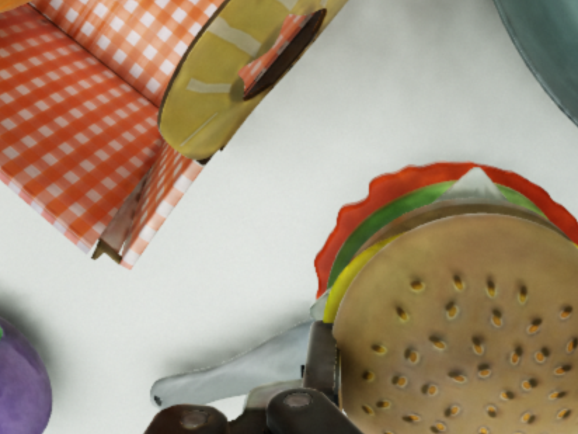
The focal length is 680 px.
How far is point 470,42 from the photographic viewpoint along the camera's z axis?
0.288 meters

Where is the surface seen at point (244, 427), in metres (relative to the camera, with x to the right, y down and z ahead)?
(-0.009, 0.038, 0.120)

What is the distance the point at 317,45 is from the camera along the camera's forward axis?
0.295 m

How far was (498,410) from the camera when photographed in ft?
0.425

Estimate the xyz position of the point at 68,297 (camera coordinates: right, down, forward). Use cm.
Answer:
(-11.5, 3.9, 33.7)

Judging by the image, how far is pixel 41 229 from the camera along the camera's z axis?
329mm

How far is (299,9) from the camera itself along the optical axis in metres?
0.183

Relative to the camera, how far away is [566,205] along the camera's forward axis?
301mm

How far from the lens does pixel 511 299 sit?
0.128m

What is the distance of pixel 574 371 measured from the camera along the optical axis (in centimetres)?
12.9

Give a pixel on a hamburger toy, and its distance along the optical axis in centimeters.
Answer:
[474,319], 12.8 centimeters
